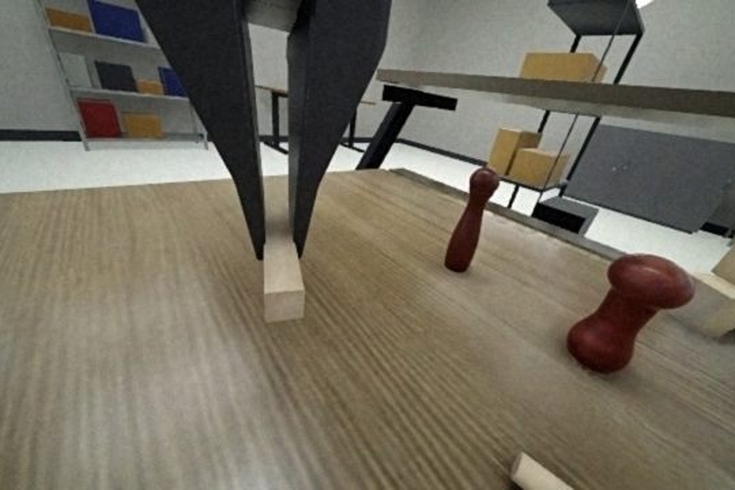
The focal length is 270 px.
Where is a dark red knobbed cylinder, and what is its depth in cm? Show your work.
Location: (594, 338)
Edges: (575, 359), (671, 261)
Size in pixels = sqrt((671 - 575)**2 + (359 - 261)**2) = 137 px
Real size ~ 5.9 cm
Distance from the camera = focal length * real size / size in pixels = 270 * 5.9 / 137 = 11.6 cm
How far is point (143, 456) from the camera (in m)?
0.080
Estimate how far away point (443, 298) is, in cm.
16.5
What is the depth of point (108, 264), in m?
0.150
